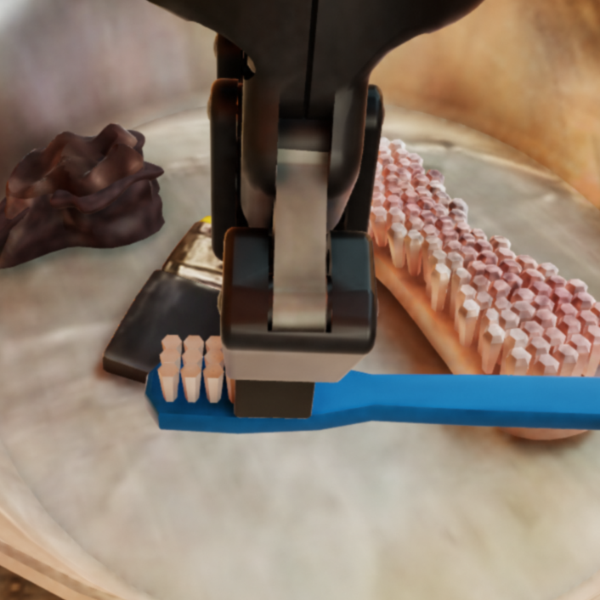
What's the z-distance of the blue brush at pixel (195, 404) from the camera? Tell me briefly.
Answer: Maybe 9.8 in.
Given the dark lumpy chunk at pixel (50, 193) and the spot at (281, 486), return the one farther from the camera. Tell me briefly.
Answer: The dark lumpy chunk at pixel (50, 193).
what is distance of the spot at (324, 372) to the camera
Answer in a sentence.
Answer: That's 7.0 in.
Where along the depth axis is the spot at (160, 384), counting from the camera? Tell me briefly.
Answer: Maybe 10.0 in.
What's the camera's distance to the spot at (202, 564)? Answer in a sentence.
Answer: I'd estimate 11.1 in.
